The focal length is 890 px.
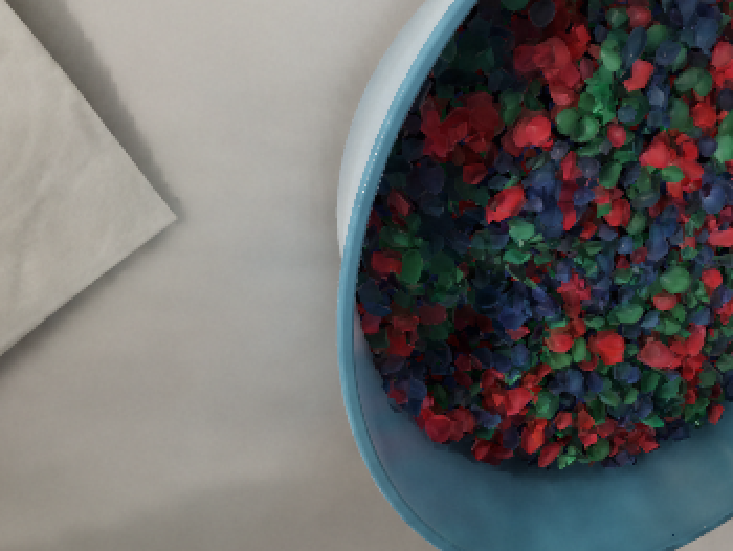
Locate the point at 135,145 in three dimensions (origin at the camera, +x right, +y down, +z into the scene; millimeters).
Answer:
(-51, -29, 200)

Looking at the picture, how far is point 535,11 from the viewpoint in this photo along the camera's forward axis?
18.5 cm

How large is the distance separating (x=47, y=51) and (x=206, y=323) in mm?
76

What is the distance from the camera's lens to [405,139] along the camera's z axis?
19.2cm

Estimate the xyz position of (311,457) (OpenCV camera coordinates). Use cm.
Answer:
(-1.6, 5.2, 25.5)

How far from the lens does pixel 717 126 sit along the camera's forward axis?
0.211 m

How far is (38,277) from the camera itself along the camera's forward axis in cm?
19.8

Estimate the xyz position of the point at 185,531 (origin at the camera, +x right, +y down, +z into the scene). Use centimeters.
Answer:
(-5.0, 7.1, 24.7)

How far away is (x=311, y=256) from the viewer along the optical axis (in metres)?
0.230

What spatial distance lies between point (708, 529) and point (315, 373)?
0.377 feet

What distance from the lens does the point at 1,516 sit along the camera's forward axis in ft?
0.727

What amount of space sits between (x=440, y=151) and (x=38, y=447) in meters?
0.121

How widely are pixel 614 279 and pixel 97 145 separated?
0.403ft

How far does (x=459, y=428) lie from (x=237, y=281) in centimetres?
6.6

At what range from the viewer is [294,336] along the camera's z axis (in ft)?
0.777

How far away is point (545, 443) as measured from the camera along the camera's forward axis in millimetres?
235

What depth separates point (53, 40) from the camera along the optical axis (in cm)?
18.5
